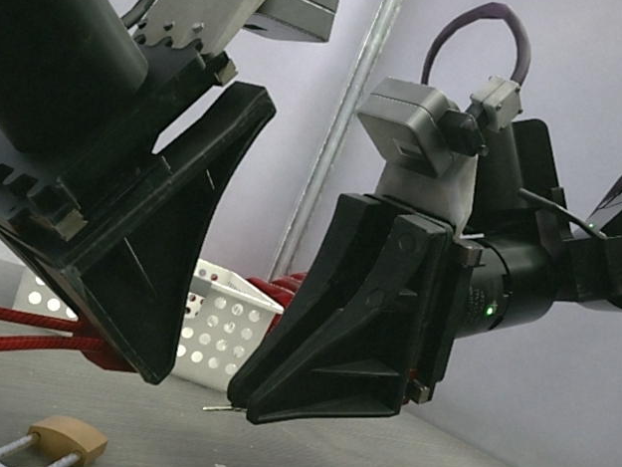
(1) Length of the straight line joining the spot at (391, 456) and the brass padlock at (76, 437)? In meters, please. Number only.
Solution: 0.359
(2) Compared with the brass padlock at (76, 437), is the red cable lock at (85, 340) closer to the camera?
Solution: yes
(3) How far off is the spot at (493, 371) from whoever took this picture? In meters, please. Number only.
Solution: 0.863
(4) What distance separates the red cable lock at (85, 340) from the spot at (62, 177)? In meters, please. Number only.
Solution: 0.076
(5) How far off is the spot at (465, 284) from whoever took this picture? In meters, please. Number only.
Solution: 0.352
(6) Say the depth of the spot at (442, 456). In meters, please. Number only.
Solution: 0.707
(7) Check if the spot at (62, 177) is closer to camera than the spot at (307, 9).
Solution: yes
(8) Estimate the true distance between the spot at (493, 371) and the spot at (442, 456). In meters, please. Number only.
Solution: 0.188
